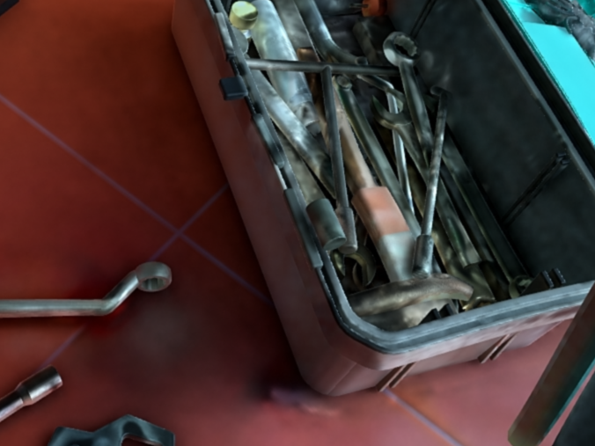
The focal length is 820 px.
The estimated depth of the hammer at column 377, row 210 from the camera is 582 mm.
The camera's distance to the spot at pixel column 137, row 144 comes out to 616 mm.
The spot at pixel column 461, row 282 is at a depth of 564 mm.
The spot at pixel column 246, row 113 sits 518 mm from the camera.
